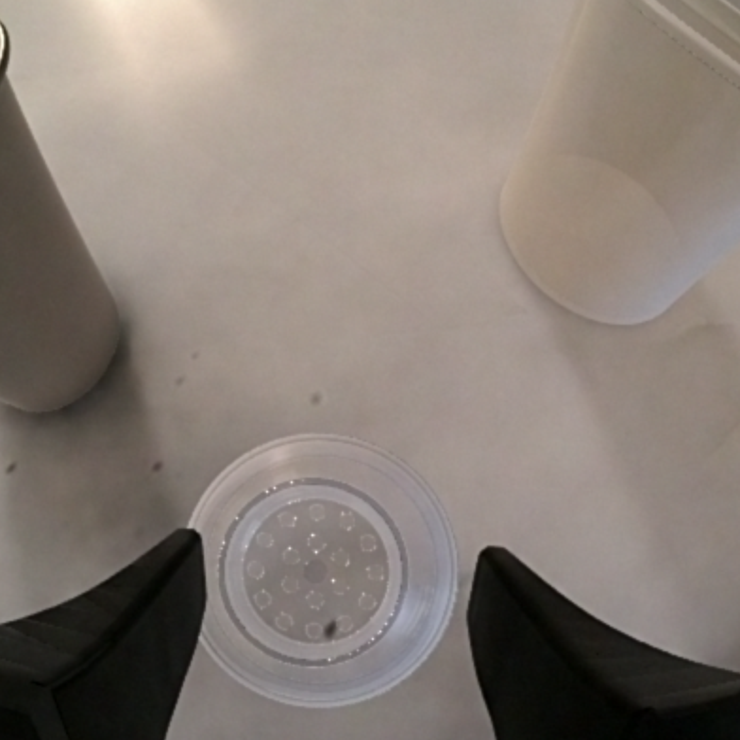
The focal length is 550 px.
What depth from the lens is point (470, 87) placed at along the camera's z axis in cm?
25.8

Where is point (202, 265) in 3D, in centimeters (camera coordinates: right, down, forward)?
(-6.6, -4.2, 21.1)

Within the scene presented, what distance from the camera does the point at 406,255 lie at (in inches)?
8.57

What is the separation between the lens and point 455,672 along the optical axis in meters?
0.164

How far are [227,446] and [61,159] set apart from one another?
171mm

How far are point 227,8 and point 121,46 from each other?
0.066 meters

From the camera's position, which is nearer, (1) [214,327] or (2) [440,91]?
(1) [214,327]

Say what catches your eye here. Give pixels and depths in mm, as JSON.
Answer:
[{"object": "clear dome", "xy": [391, 654], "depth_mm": 122}]

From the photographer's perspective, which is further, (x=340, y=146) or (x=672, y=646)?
(x=340, y=146)

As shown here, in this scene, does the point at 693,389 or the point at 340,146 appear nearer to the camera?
the point at 693,389

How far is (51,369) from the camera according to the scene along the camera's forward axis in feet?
0.515

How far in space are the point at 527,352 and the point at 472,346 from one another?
22mm

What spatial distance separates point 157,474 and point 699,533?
208mm

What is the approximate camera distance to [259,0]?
0.279 meters

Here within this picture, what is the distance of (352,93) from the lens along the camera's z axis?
25.0 cm

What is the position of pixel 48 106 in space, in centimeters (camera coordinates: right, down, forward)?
(-17.1, -14.8, 24.2)

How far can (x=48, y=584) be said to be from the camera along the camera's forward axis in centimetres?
16.4

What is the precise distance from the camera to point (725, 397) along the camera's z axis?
0.680 ft
